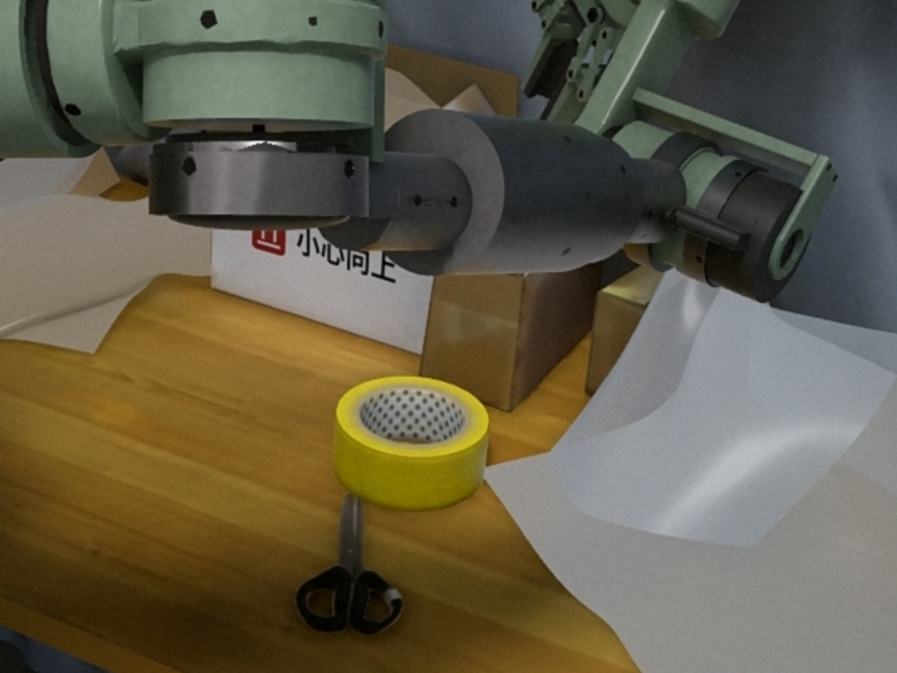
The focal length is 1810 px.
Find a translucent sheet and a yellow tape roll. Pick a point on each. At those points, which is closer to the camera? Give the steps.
Translucent sheet: pixel (744, 388), depth ≈ 121.0 cm
Yellow tape roll: pixel (456, 428), depth ≈ 135.0 cm
Compare the depths: 121.0 < 135.0
Closer: translucent sheet
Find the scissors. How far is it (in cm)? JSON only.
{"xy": [364, 578], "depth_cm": 121.6}
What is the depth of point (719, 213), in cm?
95.3
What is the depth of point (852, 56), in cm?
133.1
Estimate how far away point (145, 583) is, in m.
1.219
